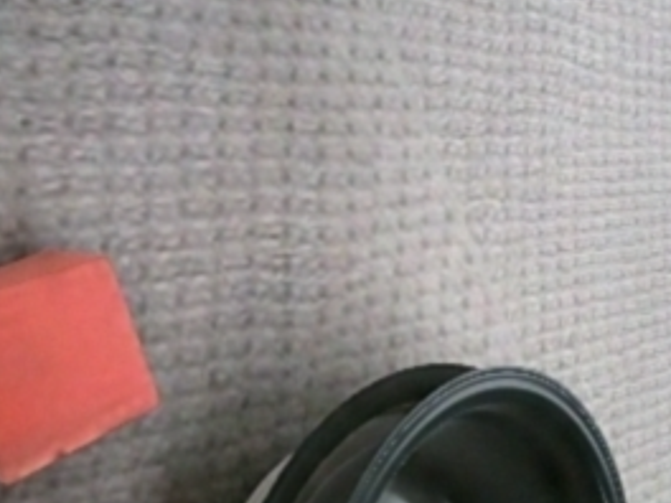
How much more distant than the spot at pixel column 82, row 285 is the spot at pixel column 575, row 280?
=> Just about 17.5 centimetres.
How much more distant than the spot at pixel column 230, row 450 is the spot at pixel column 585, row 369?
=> Just about 11.3 centimetres.
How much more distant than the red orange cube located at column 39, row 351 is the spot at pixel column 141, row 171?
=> Just about 5.6 centimetres.
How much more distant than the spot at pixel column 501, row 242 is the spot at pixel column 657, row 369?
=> Just about 6.8 centimetres.
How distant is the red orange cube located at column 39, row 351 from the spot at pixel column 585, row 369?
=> The distance is about 24.3 centimetres.
